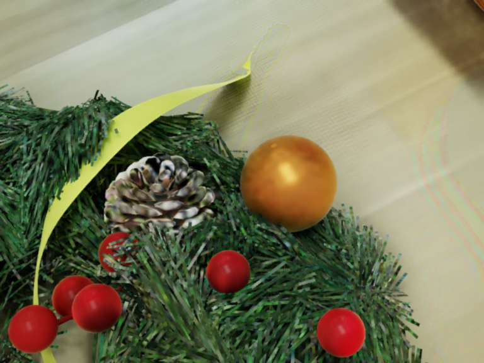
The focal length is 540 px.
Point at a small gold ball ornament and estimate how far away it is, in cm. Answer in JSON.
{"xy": [292, 193], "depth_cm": 20.1}
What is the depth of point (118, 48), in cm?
32.9
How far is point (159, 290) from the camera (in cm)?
18.5
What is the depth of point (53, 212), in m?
0.22
